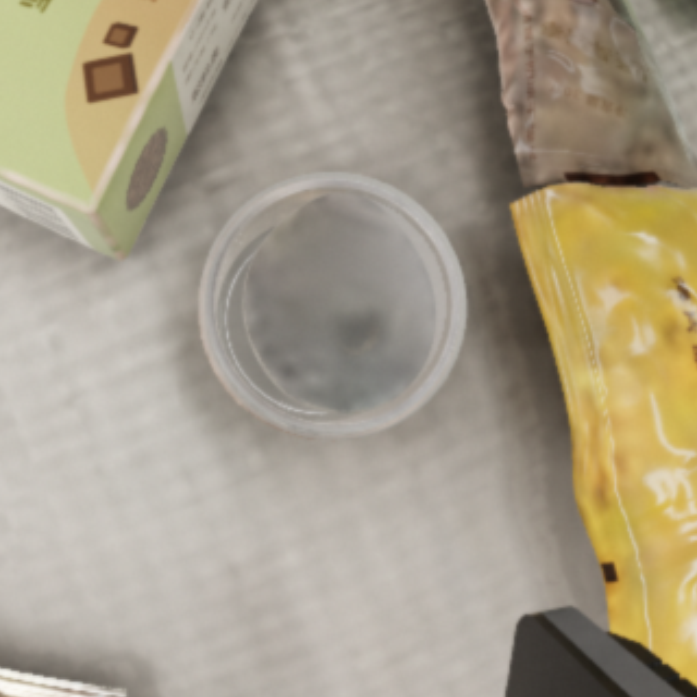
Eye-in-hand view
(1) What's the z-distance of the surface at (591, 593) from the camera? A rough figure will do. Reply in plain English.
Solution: Close to 19cm.
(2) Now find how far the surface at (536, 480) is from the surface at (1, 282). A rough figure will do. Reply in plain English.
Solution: The distance is about 17cm.
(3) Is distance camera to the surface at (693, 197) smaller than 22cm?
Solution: yes
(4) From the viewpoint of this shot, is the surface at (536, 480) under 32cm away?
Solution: yes
